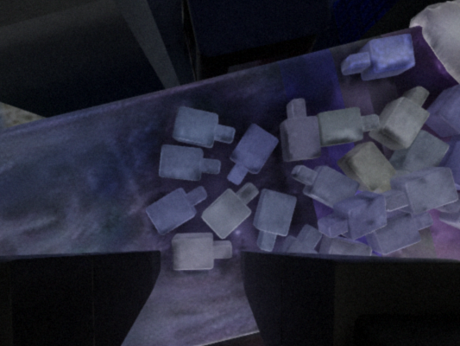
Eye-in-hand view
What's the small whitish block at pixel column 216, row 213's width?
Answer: 1.8 centimeters.
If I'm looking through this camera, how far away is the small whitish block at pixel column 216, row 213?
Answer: 10.6 centimeters.
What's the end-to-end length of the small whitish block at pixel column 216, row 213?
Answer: 3.2 centimeters.
